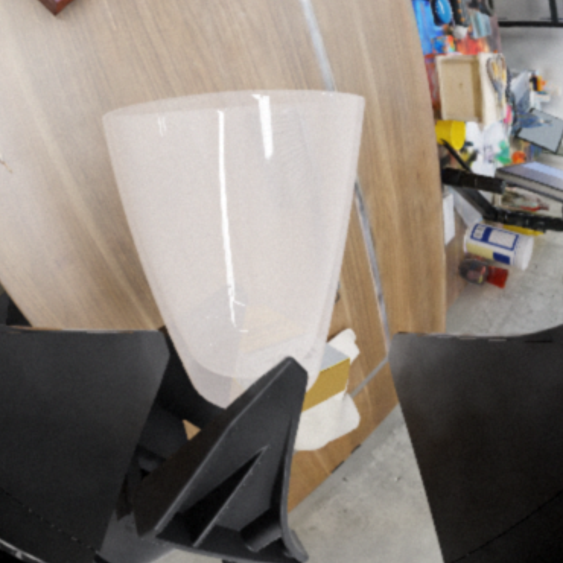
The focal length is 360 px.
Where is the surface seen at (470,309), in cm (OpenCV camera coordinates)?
(64.0, 10.2, 109.1)

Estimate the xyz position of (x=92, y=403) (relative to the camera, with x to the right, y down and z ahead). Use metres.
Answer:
(-0.042, 0.028, 0.069)

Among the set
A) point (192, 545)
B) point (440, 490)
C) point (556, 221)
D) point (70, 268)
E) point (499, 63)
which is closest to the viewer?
point (440, 490)

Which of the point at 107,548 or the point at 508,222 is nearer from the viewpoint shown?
the point at 107,548

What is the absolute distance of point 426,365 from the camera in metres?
0.078

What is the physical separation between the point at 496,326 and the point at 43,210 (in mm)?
1183

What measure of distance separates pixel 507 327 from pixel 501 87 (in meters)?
0.739

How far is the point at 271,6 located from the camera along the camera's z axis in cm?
34.3

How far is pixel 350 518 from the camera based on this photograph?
71.1 centimetres

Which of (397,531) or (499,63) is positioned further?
(397,531)

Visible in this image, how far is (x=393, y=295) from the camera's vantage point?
704mm

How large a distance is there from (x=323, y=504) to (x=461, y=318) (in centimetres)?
72.6

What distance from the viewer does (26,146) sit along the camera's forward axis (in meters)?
0.254

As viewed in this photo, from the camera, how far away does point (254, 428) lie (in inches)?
4.48

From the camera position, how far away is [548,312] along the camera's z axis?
0.951 meters

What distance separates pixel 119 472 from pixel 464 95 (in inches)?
31.21

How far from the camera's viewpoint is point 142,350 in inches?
3.74
